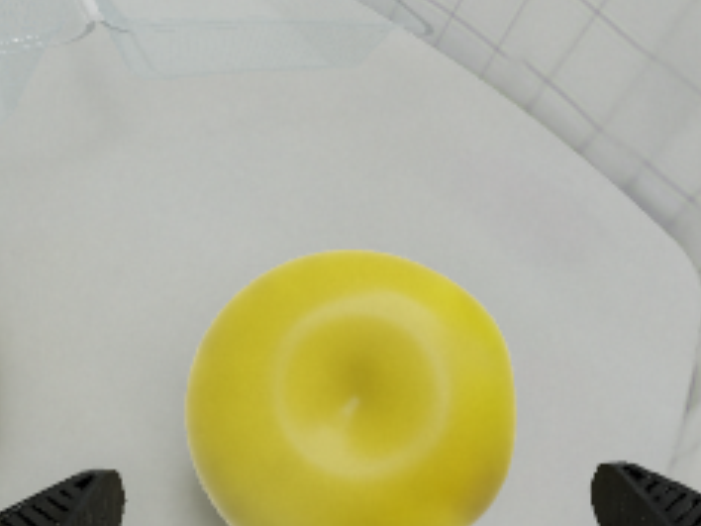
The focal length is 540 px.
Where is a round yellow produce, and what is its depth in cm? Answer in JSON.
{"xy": [334, 450], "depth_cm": 9.4}
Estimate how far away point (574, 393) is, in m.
0.21
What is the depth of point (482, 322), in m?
0.10
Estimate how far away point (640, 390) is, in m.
0.23
